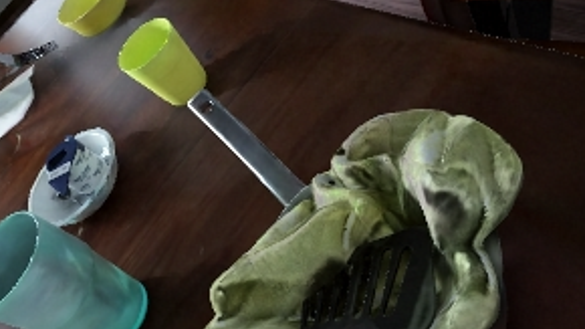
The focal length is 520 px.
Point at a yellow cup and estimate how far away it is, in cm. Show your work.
Position in the image: (144, 47)
Edge pixels: (144, 84), (185, 43)
Apparent span = √((185 − 144)² + (84 − 43)²) = 58 px
Actual span ≈ 6.6 cm
Depth = focal length × actual span ÷ apparent span = 520 × 6.6 ÷ 58 = 59.2 cm
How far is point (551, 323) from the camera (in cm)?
32.0
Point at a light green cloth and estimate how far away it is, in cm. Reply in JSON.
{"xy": [396, 178], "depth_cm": 32.9}
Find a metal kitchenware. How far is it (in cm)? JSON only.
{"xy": [220, 122], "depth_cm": 43.2}
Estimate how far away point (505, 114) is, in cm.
40.9
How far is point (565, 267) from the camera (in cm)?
33.2
